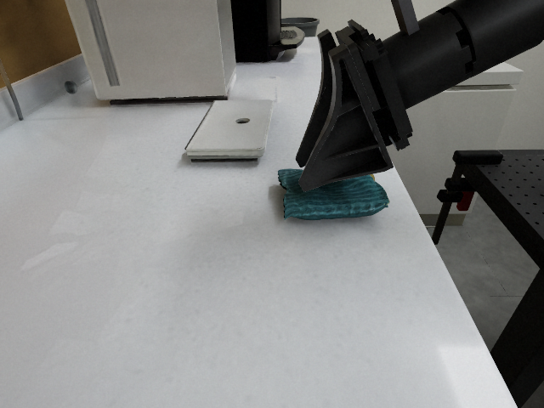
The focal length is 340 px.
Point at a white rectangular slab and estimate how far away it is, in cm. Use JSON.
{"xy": [214, 140], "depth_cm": 44.2}
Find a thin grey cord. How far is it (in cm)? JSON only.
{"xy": [7, 84], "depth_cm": 55.1}
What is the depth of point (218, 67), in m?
0.591
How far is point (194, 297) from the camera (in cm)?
26.4
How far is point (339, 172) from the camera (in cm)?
29.7
